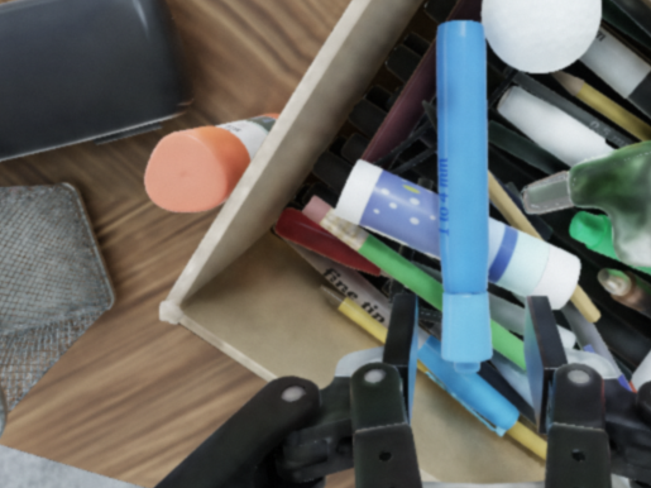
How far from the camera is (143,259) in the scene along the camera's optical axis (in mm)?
336

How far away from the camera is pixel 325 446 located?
0.482 feet

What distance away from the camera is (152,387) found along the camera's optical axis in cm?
35.7

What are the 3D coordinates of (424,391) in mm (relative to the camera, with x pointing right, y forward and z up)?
(44, 262, -64)

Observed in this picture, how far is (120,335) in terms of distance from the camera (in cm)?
35.1

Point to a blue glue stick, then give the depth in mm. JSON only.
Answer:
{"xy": [405, 215], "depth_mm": 216}

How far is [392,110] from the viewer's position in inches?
9.14

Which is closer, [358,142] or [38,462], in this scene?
[358,142]

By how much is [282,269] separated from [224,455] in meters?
0.159

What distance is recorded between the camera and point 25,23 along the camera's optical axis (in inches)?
10.99

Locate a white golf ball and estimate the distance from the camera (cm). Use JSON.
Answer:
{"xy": [539, 15], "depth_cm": 18.0}

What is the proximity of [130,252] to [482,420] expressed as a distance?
7.75 inches

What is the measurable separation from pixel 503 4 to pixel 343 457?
14.5 cm

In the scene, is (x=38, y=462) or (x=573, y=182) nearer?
(x=573, y=182)

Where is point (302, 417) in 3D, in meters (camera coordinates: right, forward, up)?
(-0.004, 0.139, -0.038)

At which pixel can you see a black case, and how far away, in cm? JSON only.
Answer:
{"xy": [80, 51], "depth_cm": 27.4}

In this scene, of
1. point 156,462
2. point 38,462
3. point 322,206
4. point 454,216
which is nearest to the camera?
point 454,216

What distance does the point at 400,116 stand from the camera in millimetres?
230

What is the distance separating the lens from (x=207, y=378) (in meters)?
0.349

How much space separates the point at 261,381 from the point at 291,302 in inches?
3.75
